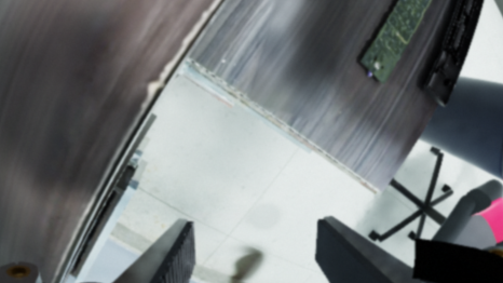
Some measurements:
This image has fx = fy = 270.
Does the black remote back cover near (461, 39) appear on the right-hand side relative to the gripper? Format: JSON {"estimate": true}
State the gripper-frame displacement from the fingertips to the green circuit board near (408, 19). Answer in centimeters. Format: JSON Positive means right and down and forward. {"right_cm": 16.5, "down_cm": -15.9, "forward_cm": 10.4}
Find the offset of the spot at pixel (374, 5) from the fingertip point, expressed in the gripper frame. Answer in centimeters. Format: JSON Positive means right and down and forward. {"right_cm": 12.4, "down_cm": -16.9, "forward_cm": 10.3}
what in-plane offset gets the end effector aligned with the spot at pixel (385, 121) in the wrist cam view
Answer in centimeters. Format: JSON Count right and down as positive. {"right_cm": 14.6, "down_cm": -5.9}
